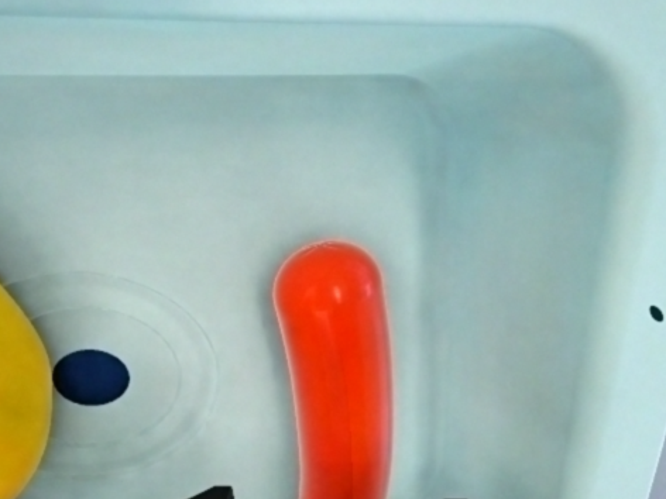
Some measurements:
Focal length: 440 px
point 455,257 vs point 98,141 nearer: point 98,141
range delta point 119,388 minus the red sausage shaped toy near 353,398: 0.041 meters
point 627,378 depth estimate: 0.083 meters
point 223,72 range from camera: 0.098 meters
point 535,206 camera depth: 0.091 meters
